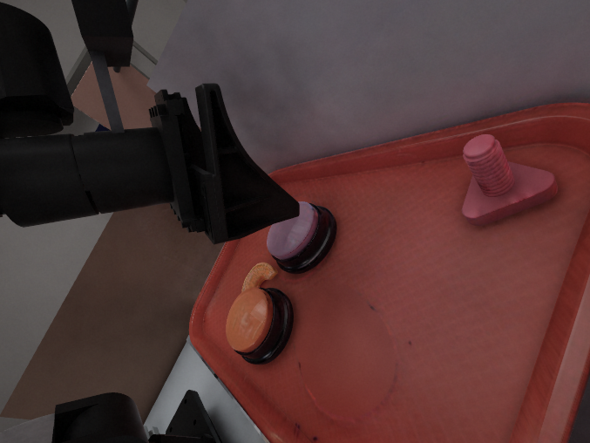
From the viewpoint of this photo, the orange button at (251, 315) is 27.2cm away.
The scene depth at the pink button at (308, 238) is 29.2cm.
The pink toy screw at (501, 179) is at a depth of 20.0cm.
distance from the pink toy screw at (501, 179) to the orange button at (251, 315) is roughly 22.4cm
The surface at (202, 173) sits 18.3cm from the camera.
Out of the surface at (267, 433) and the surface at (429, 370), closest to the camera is the surface at (429, 370).
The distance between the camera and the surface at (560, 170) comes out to 20.7cm.
